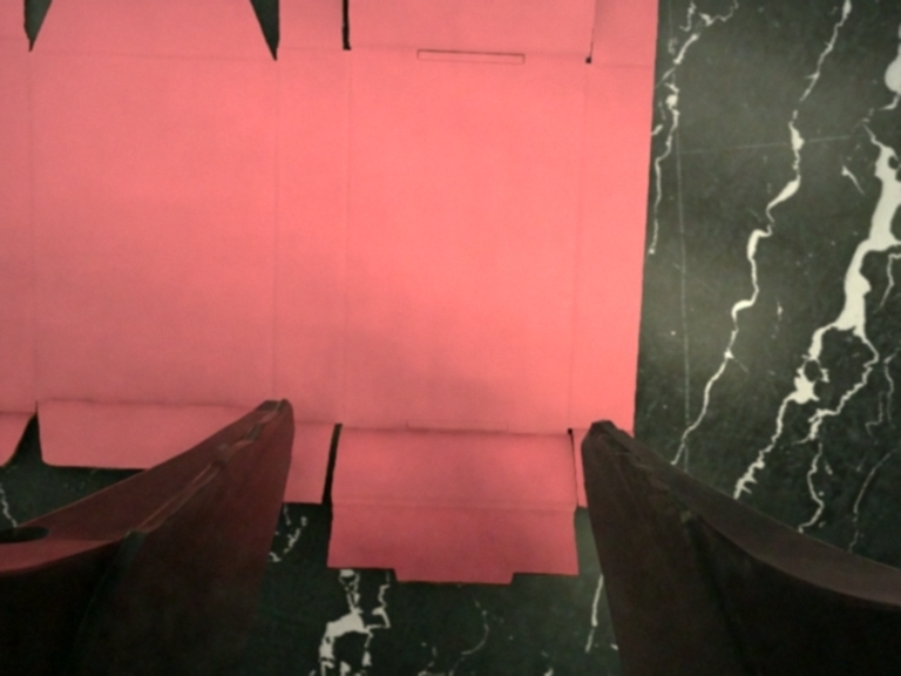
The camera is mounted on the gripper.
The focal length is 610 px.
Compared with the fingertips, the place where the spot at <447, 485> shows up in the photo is lower.
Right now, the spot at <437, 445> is 69 mm from the gripper tips.
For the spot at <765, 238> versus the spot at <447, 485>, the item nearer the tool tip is the spot at <447, 485>.
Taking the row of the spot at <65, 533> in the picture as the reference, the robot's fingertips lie above it.
